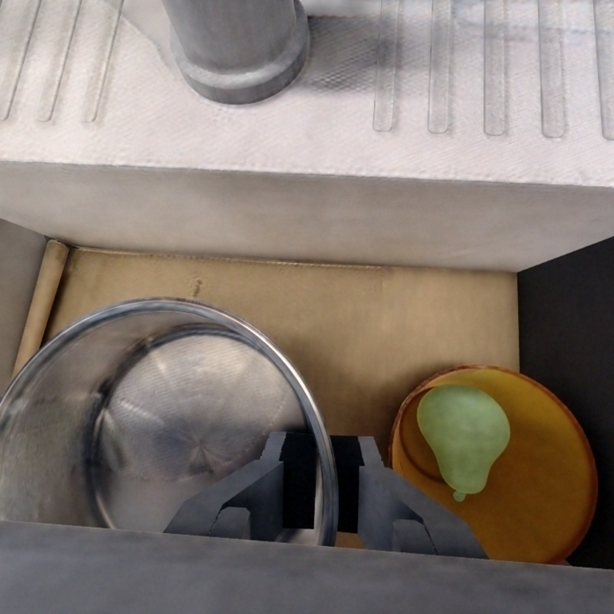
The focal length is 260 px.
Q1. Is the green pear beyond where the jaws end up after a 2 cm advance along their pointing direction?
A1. Yes

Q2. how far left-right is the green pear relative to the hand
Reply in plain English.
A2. The left/right gap between the gripper fingers and the green pear measures 6.3 cm to the right.

